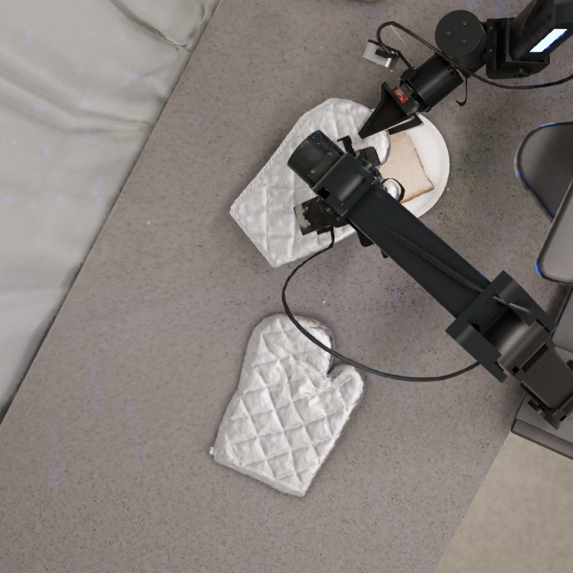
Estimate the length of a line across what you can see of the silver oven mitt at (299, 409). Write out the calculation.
Actual span: about 18.4 cm
Opposite edges: (238, 382), (343, 430)
Span in the image = sqrt((343 - 238)^2 + (430 - 382)^2) = 115 px
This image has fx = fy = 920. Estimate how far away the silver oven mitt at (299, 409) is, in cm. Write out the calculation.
Depth = focal length * actual span / span in the image = 920 * 18.4 / 115 = 147.2 cm
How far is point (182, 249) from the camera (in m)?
1.519
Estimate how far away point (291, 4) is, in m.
1.510
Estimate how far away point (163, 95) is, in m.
1.532
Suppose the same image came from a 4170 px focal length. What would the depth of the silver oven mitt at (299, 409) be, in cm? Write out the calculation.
Depth = focal length * actual span / span in the image = 4170 * 18.4 / 115 = 667.2 cm
